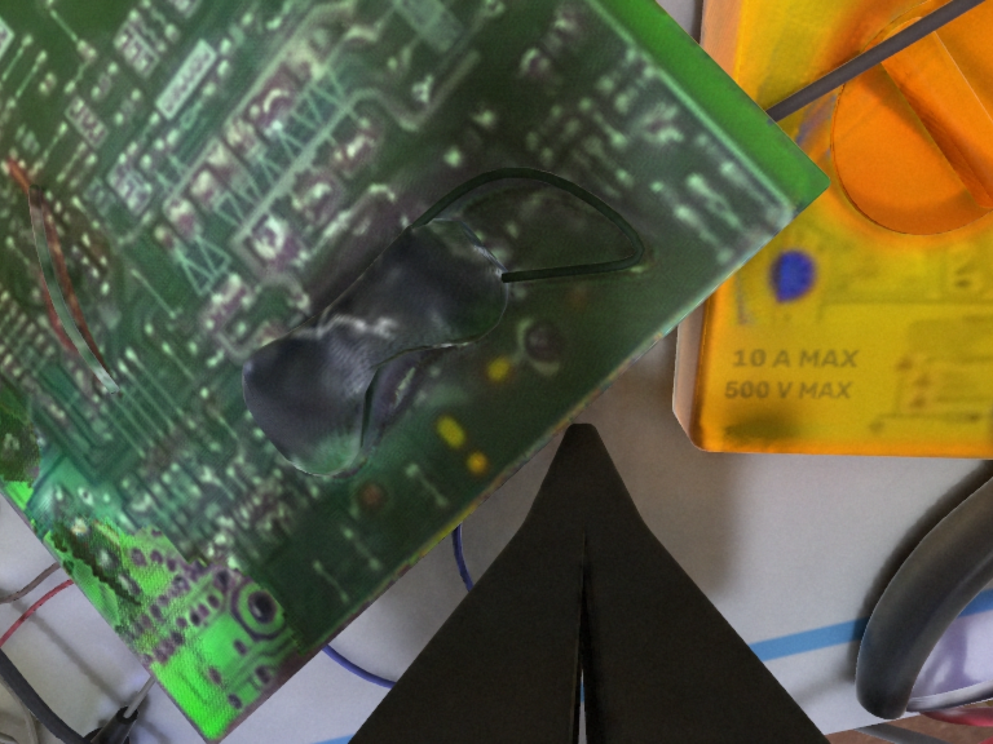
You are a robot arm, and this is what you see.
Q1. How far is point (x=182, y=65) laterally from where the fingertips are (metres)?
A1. left 0.069 metres

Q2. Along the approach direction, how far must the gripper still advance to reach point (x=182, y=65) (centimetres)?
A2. 3.4 centimetres

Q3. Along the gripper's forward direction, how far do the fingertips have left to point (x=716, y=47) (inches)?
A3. 1.6 inches

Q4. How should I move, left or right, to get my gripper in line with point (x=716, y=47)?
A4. right

